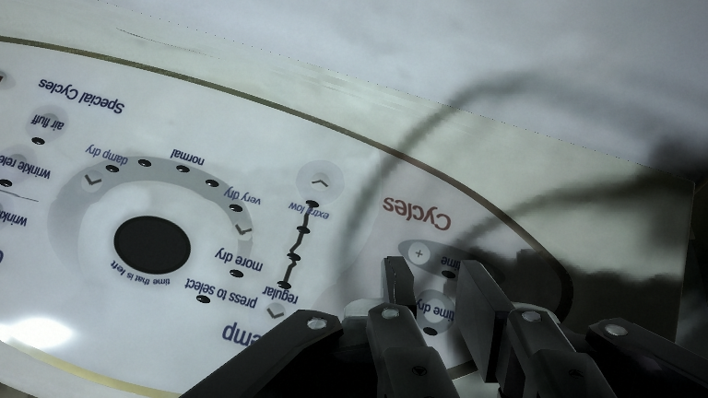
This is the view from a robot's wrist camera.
The straight-line distance between the surface at column 321, row 202 and the surface at column 112, row 370 is 110 millimetres.
The straight-line distance between the surface at column 54, row 281 and the surface at column 490, row 320 is 179 millimetres.
The straight-line distance between the surface at column 474, row 218 and the surface at column 595, row 350 is 108 millimetres.
Between the surface at column 490, row 320 and the surface at column 54, row 281, the more distant from the lens is the surface at column 54, row 281.
In camera coordinates, the surface at column 112, row 370 has a depth of 205 millimetres.
